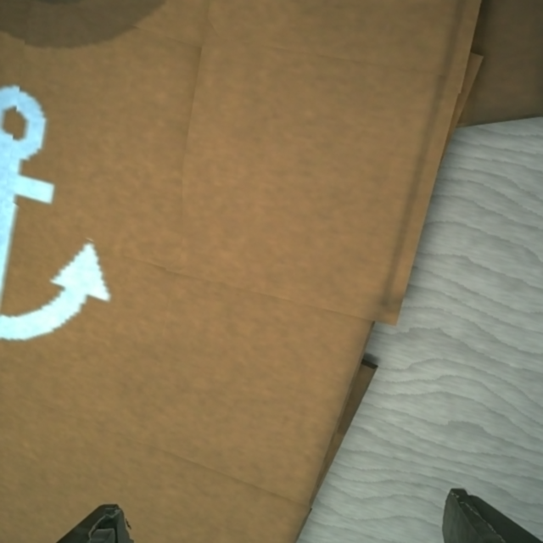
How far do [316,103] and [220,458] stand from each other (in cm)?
12.7

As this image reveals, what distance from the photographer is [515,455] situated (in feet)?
0.66

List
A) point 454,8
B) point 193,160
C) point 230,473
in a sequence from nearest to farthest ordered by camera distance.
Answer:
point 454,8 < point 193,160 < point 230,473

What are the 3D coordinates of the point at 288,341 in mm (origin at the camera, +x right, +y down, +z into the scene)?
(6, 24, 195)

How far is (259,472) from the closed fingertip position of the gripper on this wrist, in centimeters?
12.1

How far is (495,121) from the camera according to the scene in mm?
178

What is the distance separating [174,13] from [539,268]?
14.2 cm

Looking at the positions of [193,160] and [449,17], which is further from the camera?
[193,160]

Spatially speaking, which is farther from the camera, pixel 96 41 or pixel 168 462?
pixel 168 462

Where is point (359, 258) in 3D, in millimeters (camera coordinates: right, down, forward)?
(28, -4, 183)

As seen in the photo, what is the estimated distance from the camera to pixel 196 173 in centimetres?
18.7

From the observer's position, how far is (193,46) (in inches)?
7.21

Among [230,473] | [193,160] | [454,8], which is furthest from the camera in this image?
[230,473]

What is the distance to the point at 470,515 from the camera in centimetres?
7.9

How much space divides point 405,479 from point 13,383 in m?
0.15

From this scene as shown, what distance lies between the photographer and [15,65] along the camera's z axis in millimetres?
197

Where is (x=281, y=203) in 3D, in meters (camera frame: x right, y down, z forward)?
(0.003, -0.022, 0.184)

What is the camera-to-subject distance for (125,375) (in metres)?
0.21

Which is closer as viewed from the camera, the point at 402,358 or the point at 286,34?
the point at 286,34

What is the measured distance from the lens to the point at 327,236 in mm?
184

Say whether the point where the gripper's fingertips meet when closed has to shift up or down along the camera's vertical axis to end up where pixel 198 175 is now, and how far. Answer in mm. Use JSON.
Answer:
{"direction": "up", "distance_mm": 71}

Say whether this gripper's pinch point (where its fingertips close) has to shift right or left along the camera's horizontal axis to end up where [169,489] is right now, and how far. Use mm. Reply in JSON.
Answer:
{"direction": "left", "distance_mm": 41}

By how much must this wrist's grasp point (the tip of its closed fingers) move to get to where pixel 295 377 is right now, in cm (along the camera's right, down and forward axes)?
(0.6, -0.4, 10.7)

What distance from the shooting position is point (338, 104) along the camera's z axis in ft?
0.57

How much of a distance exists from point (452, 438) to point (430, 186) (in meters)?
0.09

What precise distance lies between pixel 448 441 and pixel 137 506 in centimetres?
11.7

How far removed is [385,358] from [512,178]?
7.2 cm
